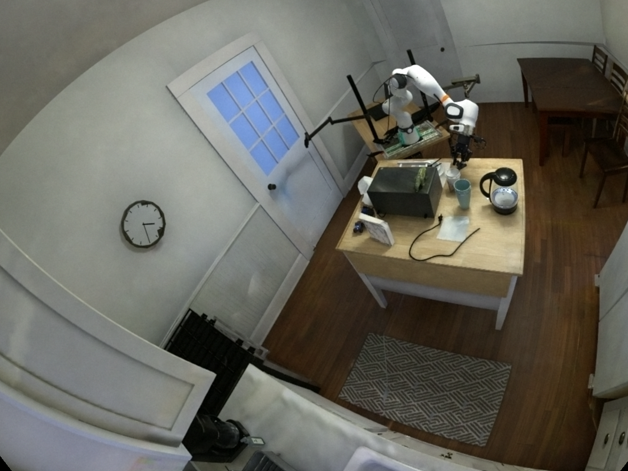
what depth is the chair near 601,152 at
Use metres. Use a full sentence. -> Looking through the camera, the chair near 601,152 is about 1.30 m away.
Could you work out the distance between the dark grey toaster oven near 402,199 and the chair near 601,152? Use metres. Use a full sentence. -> Going straight from the dark grey toaster oven near 402,199 to the chair near 601,152 covers 2.06 m.
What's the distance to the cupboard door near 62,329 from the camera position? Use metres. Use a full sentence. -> In camera coordinates, the cupboard door near 62,329 has a depth of 0.40 m.
